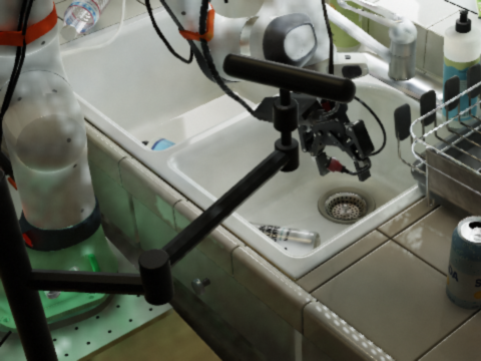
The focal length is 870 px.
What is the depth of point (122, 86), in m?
1.874
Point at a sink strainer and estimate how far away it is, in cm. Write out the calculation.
Pixel: (353, 211)
Edges: (324, 206), (366, 206)
Span in the image = 366 - 324 = 42 px
Actual span ≈ 8.1 cm
Distance from the camera = focal length · actual span / span in the image = 870 · 8.1 / 42 = 167.8 cm
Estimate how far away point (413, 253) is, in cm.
127.8
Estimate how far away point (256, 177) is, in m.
1.066
